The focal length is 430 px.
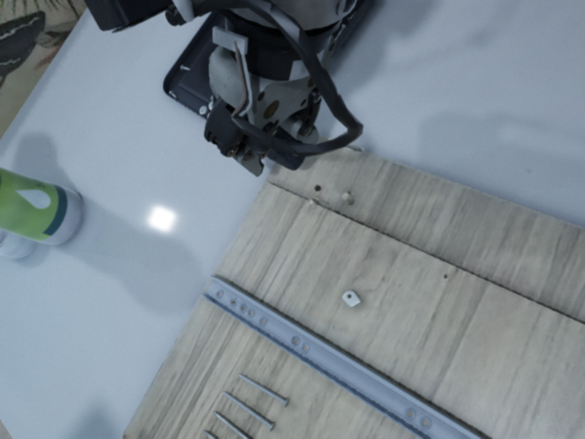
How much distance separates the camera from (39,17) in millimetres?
656

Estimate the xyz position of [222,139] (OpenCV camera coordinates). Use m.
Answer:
(-0.043, -0.048, 0.260)

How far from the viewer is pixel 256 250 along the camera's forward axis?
36.5 centimetres

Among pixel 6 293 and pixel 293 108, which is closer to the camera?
pixel 293 108

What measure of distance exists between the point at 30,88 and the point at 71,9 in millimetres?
141

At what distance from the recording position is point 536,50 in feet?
1.163

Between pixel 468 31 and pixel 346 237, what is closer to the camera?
pixel 346 237

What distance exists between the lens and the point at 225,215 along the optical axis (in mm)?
424

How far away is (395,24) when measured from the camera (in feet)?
1.350

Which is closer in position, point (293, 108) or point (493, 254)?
point (293, 108)

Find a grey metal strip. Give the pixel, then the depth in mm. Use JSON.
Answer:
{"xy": [391, 395], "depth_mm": 293}

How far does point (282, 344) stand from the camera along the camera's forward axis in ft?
1.084

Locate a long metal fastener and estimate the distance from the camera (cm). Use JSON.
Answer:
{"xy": [257, 415], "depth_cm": 31.8}

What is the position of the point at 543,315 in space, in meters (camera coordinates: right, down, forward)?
(0.162, 0.062, 0.276)

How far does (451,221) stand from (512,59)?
153 mm

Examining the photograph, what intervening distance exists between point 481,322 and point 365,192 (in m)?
0.134

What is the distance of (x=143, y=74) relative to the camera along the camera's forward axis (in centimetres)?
52.5

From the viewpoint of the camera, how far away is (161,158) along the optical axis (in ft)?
1.563

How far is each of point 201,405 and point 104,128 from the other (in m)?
0.355
